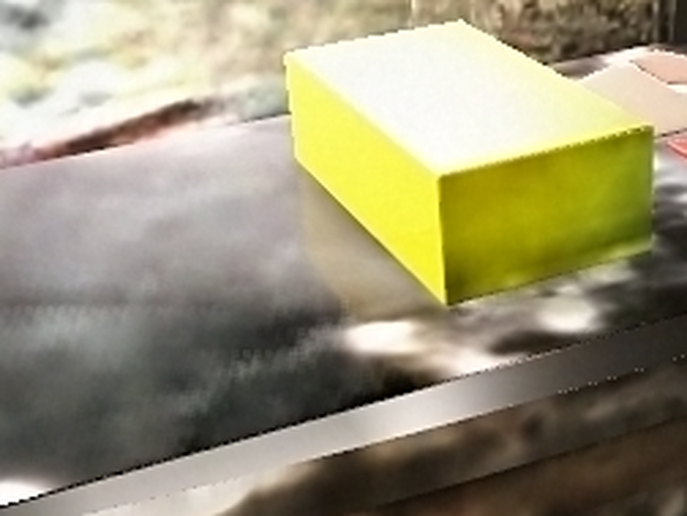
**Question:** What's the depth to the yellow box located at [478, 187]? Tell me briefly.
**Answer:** Maybe 0.470 meters.

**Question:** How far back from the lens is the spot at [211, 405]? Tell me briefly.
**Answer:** It's 0.442 meters away.

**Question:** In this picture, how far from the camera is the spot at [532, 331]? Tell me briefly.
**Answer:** 0.465 meters, roughly.

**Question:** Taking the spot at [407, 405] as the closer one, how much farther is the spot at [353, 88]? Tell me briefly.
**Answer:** By about 0.125 meters.

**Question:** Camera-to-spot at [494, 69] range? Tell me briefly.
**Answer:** About 0.564 meters from the camera.

